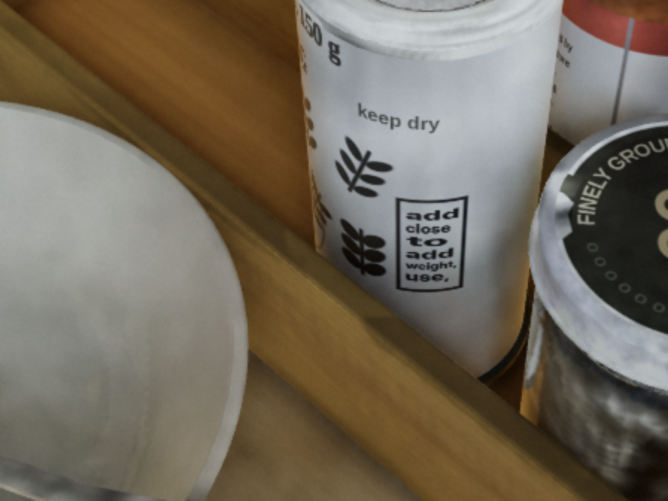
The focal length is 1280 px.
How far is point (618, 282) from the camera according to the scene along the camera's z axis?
20.4 cm

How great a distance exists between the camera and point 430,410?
9.94 inches

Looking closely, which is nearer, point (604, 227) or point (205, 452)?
point (604, 227)

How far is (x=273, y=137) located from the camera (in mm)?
344

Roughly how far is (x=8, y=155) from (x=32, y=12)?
0.095 meters

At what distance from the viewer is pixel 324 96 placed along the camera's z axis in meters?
0.230

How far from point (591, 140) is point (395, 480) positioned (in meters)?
0.102

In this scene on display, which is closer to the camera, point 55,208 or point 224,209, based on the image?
point 224,209

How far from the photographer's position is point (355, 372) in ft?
0.885

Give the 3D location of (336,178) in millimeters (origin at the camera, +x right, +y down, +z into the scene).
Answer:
(0, -14, 245)

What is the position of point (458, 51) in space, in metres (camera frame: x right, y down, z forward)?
(0.020, -0.032, 0.208)

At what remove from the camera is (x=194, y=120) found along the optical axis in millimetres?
350

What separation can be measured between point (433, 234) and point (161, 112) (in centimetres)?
12.9

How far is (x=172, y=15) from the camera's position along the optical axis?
0.376 m

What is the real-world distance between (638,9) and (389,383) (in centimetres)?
9.0

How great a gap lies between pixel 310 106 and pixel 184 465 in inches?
2.88

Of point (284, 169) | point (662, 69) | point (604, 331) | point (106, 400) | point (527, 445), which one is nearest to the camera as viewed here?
point (604, 331)

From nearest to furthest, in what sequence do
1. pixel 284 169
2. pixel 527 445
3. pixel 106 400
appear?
pixel 527 445 < pixel 106 400 < pixel 284 169

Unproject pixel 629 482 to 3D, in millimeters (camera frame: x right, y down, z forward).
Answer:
(54, 42, 230)

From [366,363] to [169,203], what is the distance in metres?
0.056

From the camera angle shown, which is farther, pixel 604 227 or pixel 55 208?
pixel 55 208

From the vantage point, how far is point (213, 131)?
34.6cm

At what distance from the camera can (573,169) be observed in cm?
22.0
